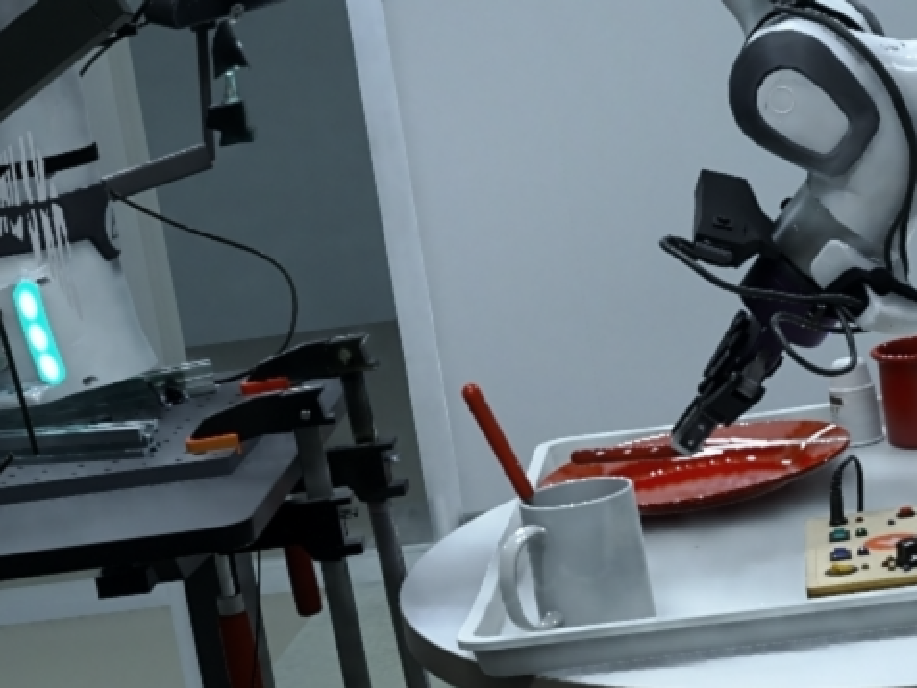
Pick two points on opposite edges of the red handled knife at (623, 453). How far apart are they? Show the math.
True size ≈ 8.0 cm
Endpoints: (571, 457), (676, 451)
Apparent size = √((676 − 571)² + (457 − 451)²) = 105 px
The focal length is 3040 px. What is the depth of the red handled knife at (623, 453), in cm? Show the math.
Distance = focal length × true size / apparent size = 3040 × 8.0 / 105 = 231.6 cm
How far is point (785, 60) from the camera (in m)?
2.116
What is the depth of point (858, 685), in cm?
190.1
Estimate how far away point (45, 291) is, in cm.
217.8
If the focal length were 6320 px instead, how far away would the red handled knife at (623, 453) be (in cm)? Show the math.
Distance = focal length × true size / apparent size = 6320 × 8.0 / 105 = 481.5 cm
